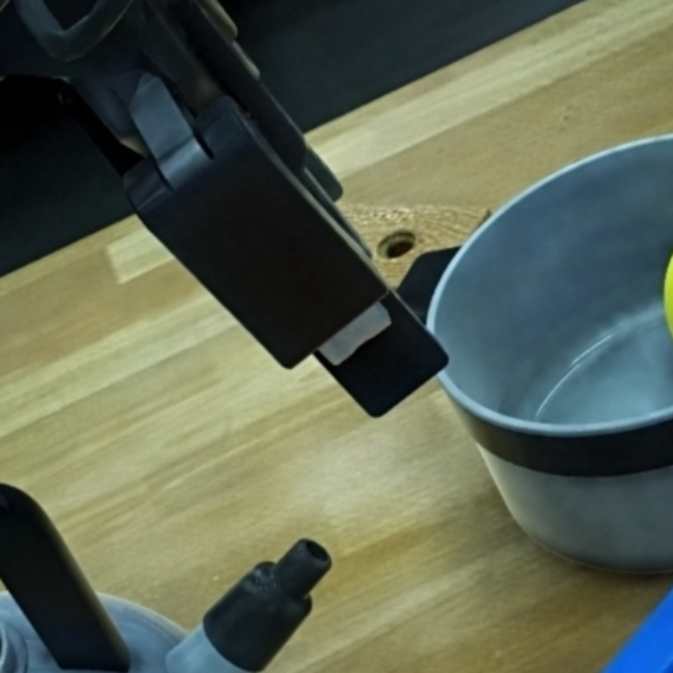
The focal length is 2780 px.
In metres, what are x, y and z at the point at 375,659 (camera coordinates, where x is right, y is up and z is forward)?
(0.011, -0.091, 0.783)

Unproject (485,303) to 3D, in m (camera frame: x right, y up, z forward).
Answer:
(0.044, 0.010, 0.816)

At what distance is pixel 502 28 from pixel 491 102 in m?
1.51

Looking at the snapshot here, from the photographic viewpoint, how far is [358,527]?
829mm

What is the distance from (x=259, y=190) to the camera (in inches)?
21.13

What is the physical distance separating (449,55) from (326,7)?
0.623ft

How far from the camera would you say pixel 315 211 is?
546 mm

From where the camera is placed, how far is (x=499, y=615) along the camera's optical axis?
778mm

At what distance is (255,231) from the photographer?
1.781 feet

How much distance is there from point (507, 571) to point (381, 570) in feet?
0.14

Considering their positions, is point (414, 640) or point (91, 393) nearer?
point (414, 640)

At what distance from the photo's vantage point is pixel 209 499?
866 millimetres

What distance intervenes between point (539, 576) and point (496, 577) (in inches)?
0.53

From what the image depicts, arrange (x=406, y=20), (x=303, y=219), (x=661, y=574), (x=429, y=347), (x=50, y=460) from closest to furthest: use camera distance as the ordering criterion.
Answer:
1. (x=303, y=219)
2. (x=429, y=347)
3. (x=661, y=574)
4. (x=50, y=460)
5. (x=406, y=20)

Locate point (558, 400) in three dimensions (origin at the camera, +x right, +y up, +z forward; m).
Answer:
(0.066, -0.019, 0.833)

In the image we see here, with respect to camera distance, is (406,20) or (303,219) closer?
(303,219)

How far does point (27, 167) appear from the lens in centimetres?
259.9

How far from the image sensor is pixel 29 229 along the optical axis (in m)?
2.52

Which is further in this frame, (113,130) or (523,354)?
(523,354)

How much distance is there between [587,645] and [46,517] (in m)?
0.16

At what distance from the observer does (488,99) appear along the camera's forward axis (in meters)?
0.98

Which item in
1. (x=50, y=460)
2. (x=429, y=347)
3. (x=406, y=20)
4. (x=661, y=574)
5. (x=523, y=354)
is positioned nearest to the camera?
(x=429, y=347)

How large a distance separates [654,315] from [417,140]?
0.520 ft
